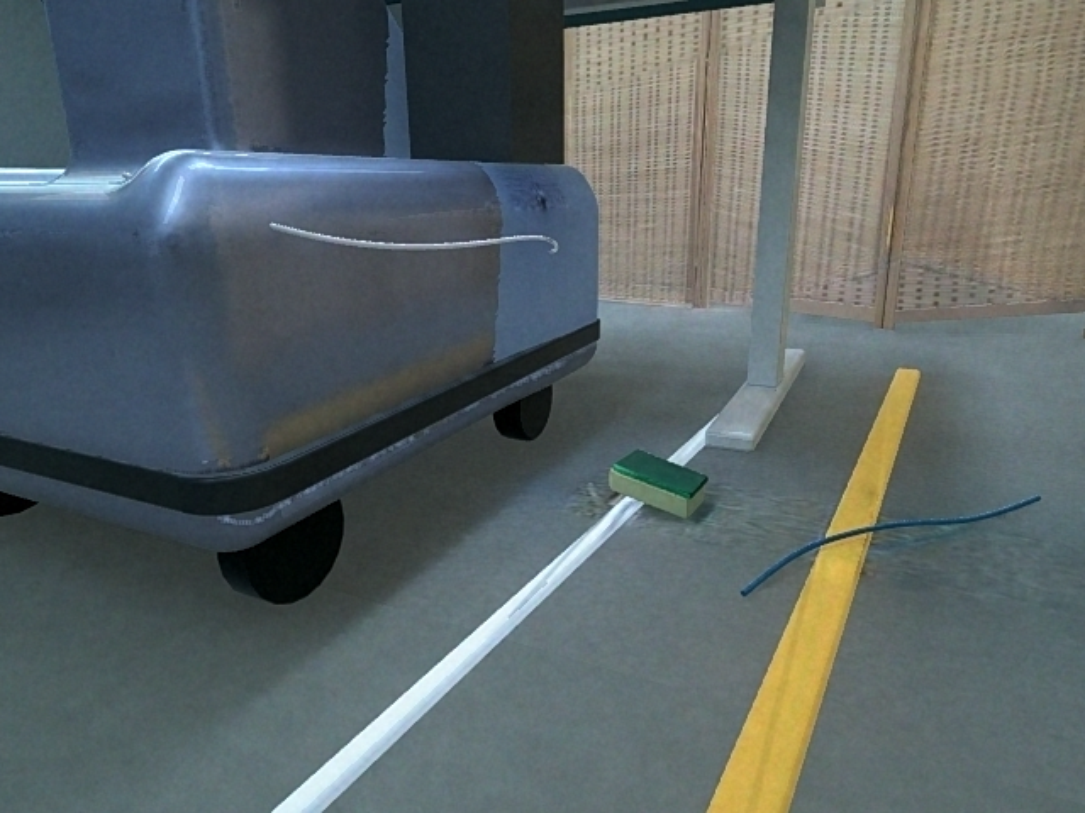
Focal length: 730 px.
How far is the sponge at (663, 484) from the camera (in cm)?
85.9
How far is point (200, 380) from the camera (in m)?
0.498
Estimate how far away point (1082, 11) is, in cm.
156.6
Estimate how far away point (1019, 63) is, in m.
1.625
